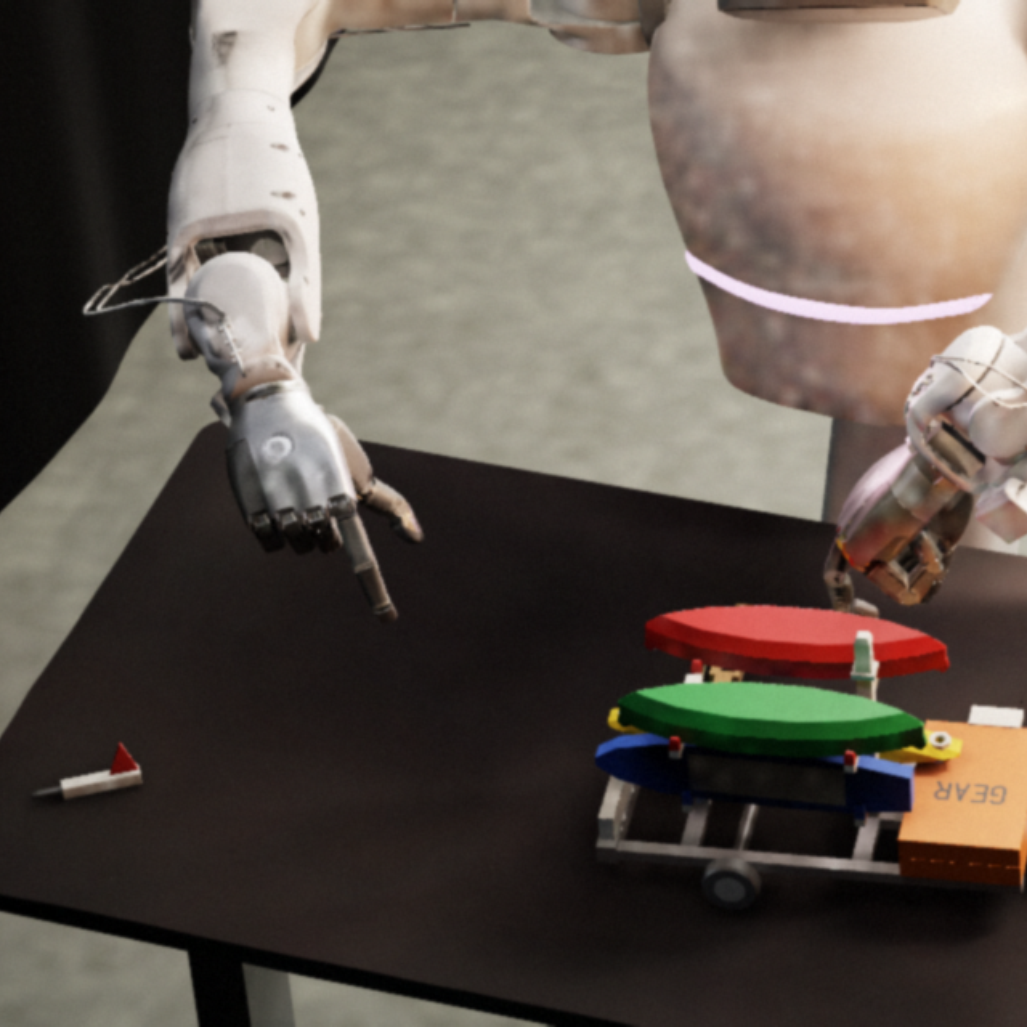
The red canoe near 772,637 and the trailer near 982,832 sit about 0.2 metres from each other.
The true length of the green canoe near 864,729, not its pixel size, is 0.2 metres.
